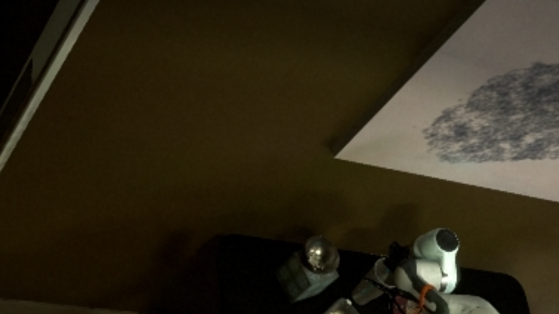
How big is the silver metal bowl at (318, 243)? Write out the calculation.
Actual span ≈ 12.4 cm
Edges: (305, 241), (335, 270)
Apparent span = sqrt((335 - 305)^2 + (270 - 241)^2) = 42 px
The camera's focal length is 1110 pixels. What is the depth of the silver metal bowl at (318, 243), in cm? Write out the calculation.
Depth = focal length * actual span / apparent span = 1110 * 12.4 / 42 = 327.7 cm
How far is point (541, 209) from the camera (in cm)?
355.8
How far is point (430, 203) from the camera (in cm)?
341.0
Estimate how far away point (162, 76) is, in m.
2.662
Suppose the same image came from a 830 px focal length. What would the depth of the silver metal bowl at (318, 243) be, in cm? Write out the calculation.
Depth = focal length * actual span / apparent span = 830 * 12.4 / 42 = 245.0 cm
